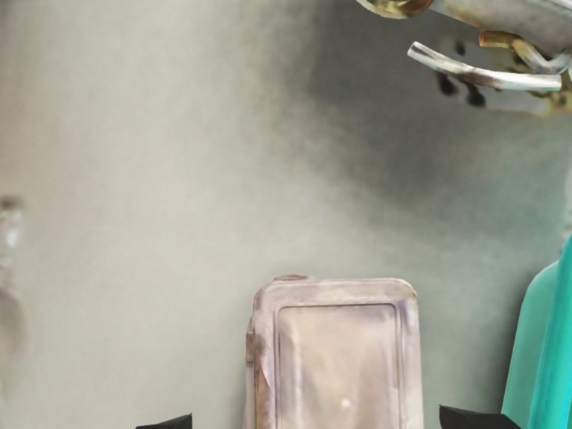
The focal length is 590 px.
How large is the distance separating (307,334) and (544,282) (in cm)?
11.7

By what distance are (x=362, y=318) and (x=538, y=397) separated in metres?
0.070

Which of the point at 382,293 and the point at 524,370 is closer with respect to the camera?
the point at 382,293

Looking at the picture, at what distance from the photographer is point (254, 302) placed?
0.237 metres

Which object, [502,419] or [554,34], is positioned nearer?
[502,419]

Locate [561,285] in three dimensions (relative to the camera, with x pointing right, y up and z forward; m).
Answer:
(0.102, -0.026, 0.220)

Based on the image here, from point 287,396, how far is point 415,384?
0.169 ft

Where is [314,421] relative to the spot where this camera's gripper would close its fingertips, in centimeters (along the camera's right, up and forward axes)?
(0.1, -0.8, 0.8)

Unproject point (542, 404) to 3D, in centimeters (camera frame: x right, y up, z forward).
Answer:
(9.2, -6.8, 21.4)

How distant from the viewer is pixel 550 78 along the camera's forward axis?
0.693ft

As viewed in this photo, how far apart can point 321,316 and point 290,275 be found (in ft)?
0.125

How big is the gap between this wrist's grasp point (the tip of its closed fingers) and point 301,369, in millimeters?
16

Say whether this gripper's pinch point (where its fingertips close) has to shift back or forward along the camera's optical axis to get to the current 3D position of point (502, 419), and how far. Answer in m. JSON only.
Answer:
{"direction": "back", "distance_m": 0.046}

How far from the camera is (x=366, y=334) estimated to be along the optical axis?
0.239 meters

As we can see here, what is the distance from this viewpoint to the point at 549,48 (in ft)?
0.736

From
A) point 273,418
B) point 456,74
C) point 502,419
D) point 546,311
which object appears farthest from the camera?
point 546,311

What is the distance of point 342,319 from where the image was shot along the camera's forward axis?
0.238 m

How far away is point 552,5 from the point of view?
0.651 ft

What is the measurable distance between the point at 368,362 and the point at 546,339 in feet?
0.220

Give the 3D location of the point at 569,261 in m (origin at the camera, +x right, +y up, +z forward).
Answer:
(0.105, -0.017, 0.220)

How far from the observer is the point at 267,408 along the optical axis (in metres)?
0.232

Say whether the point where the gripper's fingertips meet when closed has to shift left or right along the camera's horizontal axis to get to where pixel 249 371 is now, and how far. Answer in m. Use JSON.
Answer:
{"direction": "left", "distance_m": 0.025}

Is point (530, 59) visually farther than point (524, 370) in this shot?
No

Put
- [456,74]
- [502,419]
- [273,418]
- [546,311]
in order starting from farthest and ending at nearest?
1. [546,311]
2. [273,418]
3. [456,74]
4. [502,419]

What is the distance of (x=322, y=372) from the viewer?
236 millimetres

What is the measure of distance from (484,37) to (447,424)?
5.44 inches

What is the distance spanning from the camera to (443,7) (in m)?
0.224
